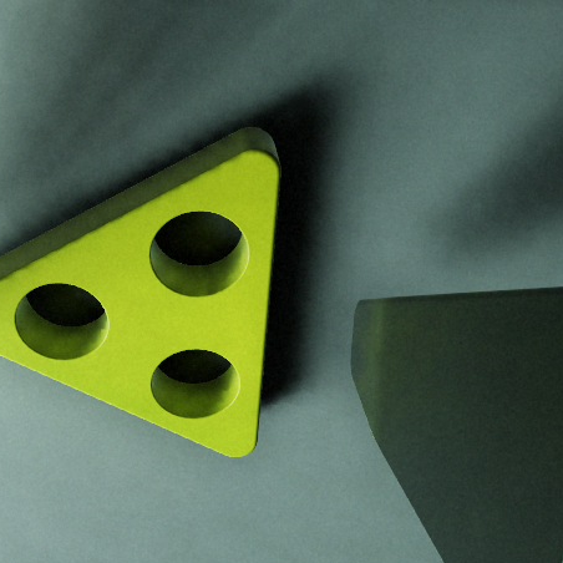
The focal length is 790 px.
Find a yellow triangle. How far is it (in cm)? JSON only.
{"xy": [101, 250], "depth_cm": 10.4}
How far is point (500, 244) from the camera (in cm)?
11.4
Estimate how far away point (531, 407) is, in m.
0.06
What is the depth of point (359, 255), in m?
0.12
